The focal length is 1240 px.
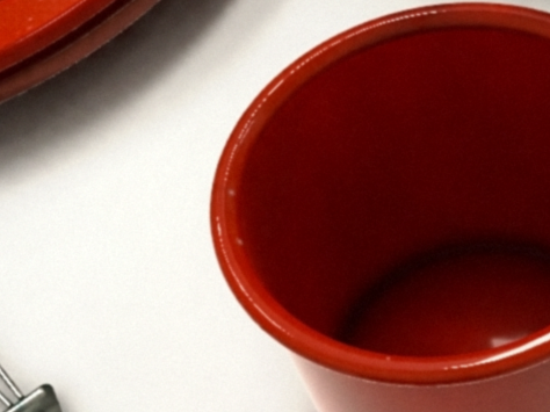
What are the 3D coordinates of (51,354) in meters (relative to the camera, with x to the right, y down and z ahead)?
(-0.060, 0.040, 0.334)

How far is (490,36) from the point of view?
26.0cm

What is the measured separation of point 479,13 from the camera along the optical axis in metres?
0.26

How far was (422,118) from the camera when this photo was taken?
0.28 m

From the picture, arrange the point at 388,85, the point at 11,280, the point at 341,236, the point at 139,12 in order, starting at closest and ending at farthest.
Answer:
the point at 388,85 < the point at 341,236 < the point at 11,280 < the point at 139,12

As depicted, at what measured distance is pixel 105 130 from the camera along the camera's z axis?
0.38 meters

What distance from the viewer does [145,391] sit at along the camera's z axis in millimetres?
319

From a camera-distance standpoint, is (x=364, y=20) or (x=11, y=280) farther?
(x=364, y=20)

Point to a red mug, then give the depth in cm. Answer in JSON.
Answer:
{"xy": [352, 188], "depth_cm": 29.1}

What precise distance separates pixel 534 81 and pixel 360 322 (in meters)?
0.08

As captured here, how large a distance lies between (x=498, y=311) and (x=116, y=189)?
0.12 metres

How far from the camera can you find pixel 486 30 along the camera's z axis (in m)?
0.26

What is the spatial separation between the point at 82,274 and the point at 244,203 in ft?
0.36

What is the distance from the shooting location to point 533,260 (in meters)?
0.31

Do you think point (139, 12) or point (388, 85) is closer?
point (388, 85)

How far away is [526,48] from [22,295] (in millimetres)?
163

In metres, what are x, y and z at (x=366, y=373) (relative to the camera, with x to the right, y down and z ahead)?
(0.016, 0.029, 0.213)

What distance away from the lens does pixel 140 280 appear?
0.34m
